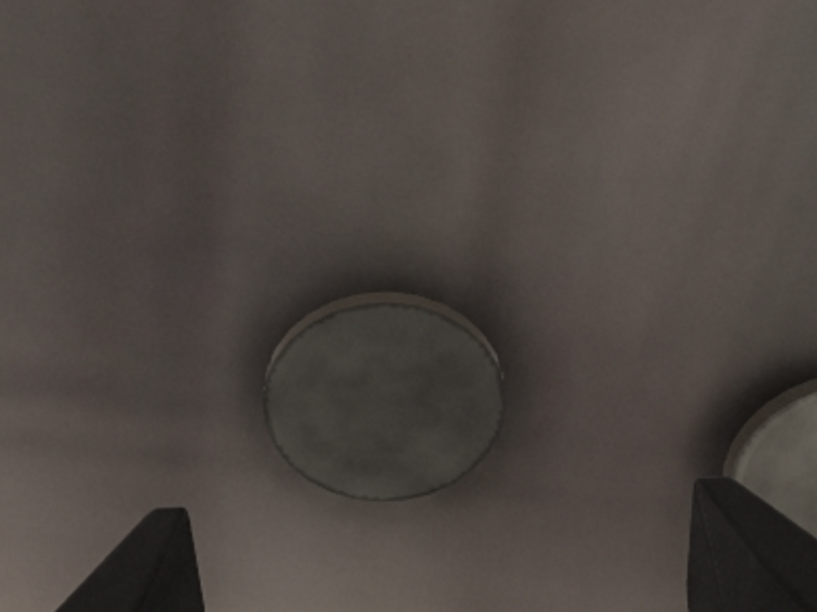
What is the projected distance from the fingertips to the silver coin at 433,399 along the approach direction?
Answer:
2.3 cm.
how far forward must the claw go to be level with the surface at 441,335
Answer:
2.3 cm.
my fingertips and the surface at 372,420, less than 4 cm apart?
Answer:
Yes.
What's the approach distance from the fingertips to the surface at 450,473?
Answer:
2.3 cm.
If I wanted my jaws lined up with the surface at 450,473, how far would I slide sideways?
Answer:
Right by 0.3 cm.
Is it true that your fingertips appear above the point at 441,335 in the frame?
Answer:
No.
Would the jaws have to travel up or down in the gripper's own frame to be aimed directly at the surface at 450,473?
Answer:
Down.
